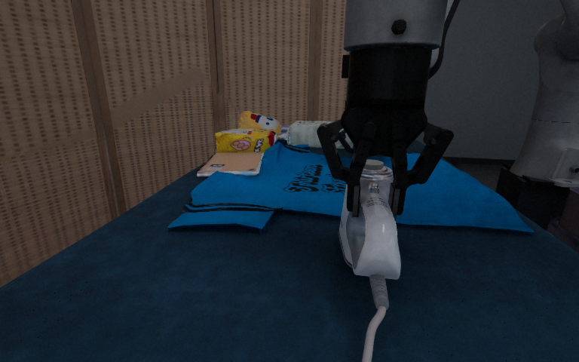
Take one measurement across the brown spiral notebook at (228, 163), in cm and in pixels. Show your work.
Actual size ≈ 15.1 cm
Endpoints: (203, 164), (261, 163)
Size in pixels = √((261 − 203)² + (164 − 163)²) = 58 px
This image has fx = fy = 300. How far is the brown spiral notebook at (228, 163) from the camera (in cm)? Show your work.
Depth = focal length × actual size / size in pixels = 300 × 15.1 / 58 = 78.1 cm
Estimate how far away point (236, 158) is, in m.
0.853
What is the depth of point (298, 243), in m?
0.437
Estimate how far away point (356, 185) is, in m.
0.328
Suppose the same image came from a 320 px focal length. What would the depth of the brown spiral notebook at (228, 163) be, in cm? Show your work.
Depth = focal length × actual size / size in pixels = 320 × 15.1 / 58 = 83.3 cm
